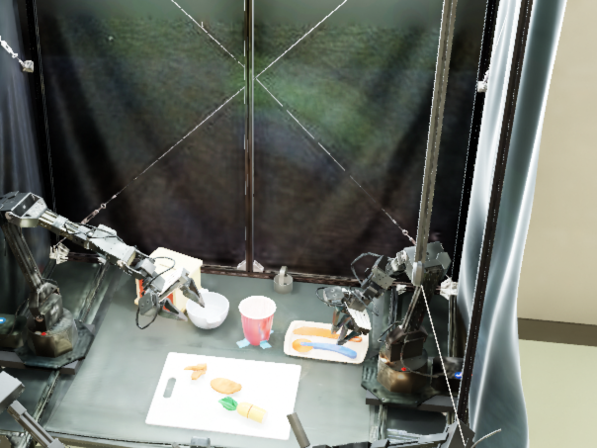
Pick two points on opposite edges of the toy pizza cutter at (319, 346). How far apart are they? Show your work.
Actual size ≈ 18.0 cm
Edge pixels: (291, 343), (356, 352)
Size in the image = sqrt((356 - 291)^2 + (352 - 343)^2) = 66 px
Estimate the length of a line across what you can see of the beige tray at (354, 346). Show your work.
Actual size ≈ 22.7 cm
Edge pixels: (285, 336), (367, 347)
Size in the image = sqrt((367 - 285)^2 + (347 - 336)^2) = 83 px
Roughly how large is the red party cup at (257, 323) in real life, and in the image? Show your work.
Actual size ≈ 13.5 cm
Edge pixels: (257, 295), (257, 345)
Size in the image = 345 - 295 = 50 px
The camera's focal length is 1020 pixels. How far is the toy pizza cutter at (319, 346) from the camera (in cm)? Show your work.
Depth = focal length * actual size / size in the image = 1020 * 18.0 / 66 = 278.2 cm
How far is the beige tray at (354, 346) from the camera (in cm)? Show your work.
Depth = focal length * actual size / size in the image = 1020 * 22.7 / 83 = 279.0 cm
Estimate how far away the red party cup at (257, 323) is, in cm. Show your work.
Depth = focal length * actual size / size in the image = 1020 * 13.5 / 50 = 275.4 cm
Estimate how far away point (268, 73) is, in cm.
267.3
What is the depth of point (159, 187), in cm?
293.8
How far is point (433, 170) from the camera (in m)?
1.779
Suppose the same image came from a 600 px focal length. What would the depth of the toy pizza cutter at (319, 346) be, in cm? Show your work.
Depth = focal length * actual size / size in the image = 600 * 18.0 / 66 = 163.6 cm
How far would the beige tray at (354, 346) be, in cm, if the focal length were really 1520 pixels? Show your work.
Depth = focal length * actual size / size in the image = 1520 * 22.7 / 83 = 415.7 cm
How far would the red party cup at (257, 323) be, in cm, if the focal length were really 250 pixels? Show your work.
Depth = focal length * actual size / size in the image = 250 * 13.5 / 50 = 67.5 cm
